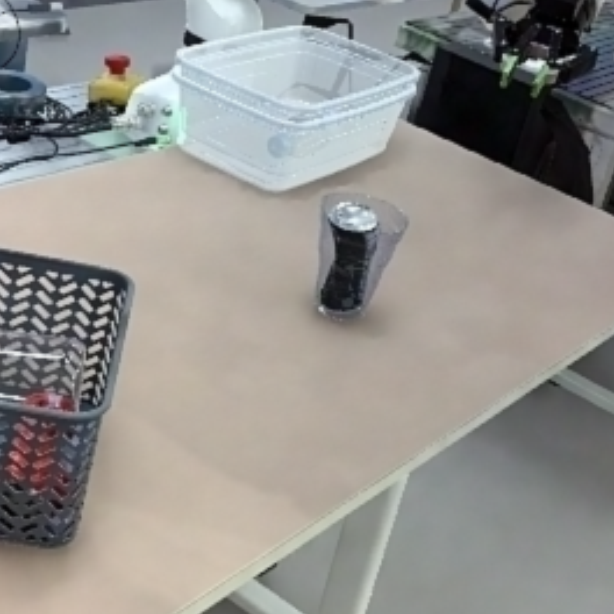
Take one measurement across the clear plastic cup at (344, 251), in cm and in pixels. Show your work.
True size ≈ 13.3 cm
Edges: (317, 308), (371, 197)
Size in pixels = √((371 − 317)² + (308 − 197)²) = 123 px
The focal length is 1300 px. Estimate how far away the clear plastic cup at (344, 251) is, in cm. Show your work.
Distance from the camera = focal length × true size / size in pixels = 1300 × 13.3 / 123 = 140.6 cm
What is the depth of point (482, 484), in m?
2.73
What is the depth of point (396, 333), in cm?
137.1
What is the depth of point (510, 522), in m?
2.63
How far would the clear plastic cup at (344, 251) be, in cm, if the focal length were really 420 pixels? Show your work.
Distance from the camera = focal length × true size / size in pixels = 420 × 13.3 / 123 = 45.4 cm
